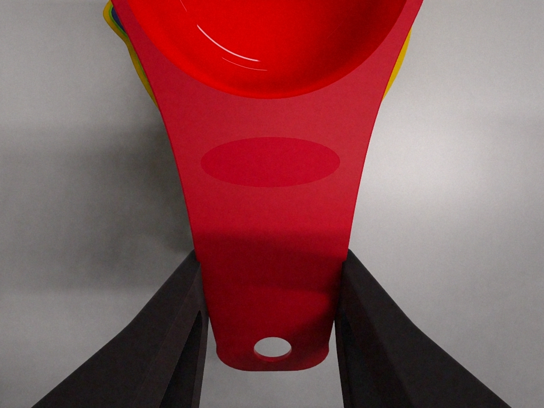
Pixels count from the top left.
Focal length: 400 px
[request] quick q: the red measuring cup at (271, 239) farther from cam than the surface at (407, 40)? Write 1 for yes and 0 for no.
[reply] 0
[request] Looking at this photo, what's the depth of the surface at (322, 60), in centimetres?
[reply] 9.9 centimetres
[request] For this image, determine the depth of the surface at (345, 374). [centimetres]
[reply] 9.0 centimetres
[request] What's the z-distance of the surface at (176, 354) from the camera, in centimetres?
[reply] 7.1 centimetres
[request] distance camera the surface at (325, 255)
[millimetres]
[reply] 90 millimetres
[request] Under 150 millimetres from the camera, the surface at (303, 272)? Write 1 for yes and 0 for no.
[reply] 1
